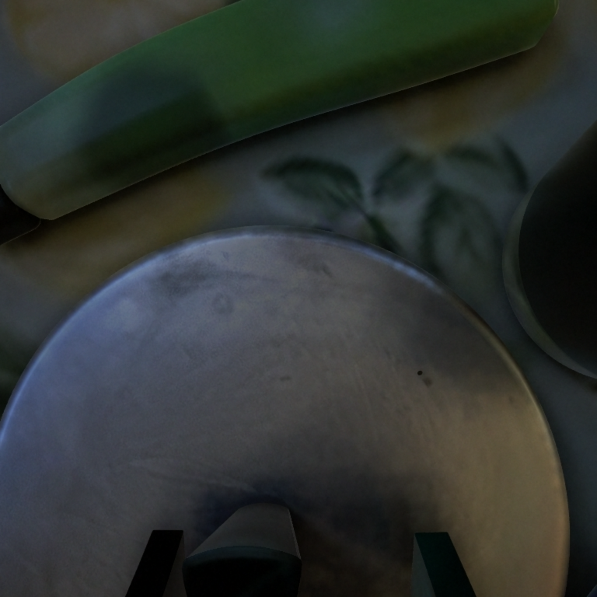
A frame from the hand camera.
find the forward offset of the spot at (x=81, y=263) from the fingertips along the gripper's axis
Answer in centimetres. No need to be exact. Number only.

6

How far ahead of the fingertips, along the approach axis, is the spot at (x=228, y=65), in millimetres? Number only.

55

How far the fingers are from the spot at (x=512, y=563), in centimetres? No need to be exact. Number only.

5

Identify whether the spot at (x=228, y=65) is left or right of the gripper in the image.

left

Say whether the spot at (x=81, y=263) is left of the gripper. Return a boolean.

true

